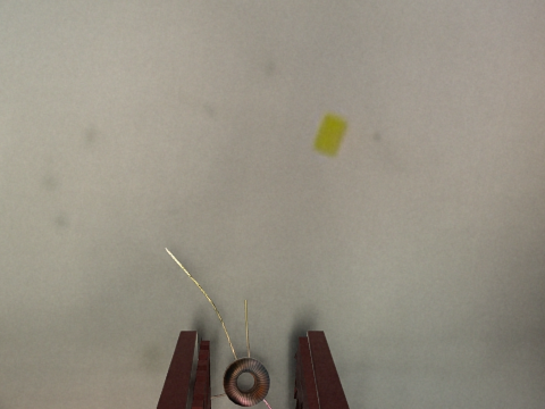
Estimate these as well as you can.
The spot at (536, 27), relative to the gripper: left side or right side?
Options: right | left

right

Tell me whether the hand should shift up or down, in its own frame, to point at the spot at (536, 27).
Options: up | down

up

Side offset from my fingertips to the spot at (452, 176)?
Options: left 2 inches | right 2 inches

right 2 inches

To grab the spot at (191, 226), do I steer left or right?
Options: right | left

left

